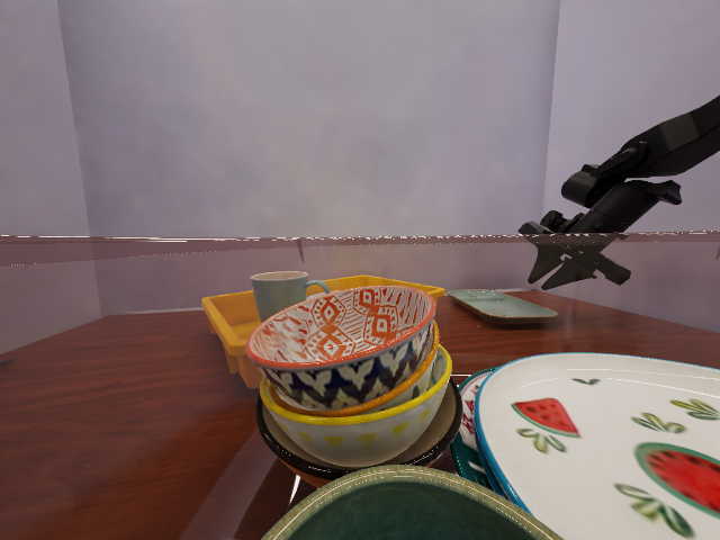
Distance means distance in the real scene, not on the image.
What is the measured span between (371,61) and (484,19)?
13.35 inches

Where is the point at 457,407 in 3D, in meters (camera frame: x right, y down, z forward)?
(0.055, 0.078, 0.130)

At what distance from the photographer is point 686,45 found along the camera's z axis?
432 mm

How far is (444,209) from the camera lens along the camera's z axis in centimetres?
66.8

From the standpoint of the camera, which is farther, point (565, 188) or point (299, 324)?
point (565, 188)

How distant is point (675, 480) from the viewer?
0.353 ft

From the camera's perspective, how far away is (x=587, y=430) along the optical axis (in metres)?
0.139

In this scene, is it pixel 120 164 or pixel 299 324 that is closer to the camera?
pixel 299 324

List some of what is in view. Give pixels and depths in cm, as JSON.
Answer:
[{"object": "yellow rimmed bowl", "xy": [374, 450], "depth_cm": 10.4}]

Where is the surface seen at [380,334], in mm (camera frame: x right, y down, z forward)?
(17, 53, 186)

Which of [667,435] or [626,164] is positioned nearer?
[667,435]

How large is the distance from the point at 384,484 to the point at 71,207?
2.565ft

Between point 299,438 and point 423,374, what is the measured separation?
0.216ft

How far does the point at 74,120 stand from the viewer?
502 mm

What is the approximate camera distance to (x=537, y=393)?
175mm

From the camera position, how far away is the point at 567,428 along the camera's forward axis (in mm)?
142

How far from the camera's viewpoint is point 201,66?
528mm

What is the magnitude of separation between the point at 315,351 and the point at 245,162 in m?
0.564
